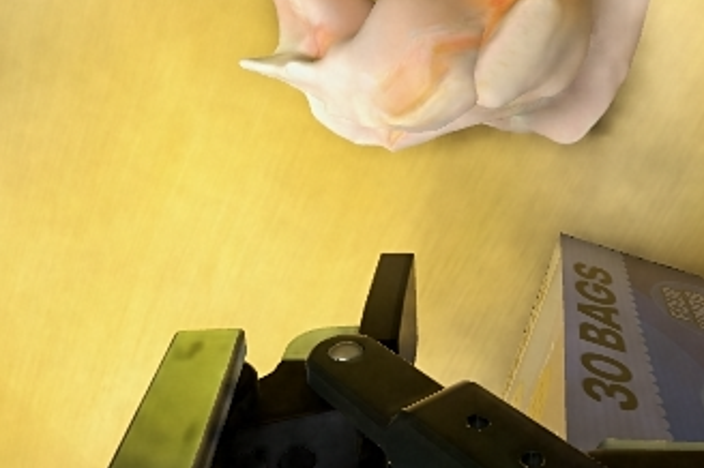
Q1. Is the surface at column 471, row 9 left or right of the robot hand?
A1. left

Q2. You're trying to reach the pale pink cloth at column 456, row 54. Move left or right?
A2. left

Q3. Find the distance between the pale pink cloth at column 456, row 54 and the camera. (Unit: cm)
A3. roughly 34.0 centimeters

Q4. Should the arm shift up or down, in the image from its camera, to be aimed at the pale pink cloth at column 456, row 54?
A4. up

Q5. Along the gripper frame's vertical axis, how far is the surface at column 471, row 9 from where the gripper points in cm?
A5. 3.3 centimeters up

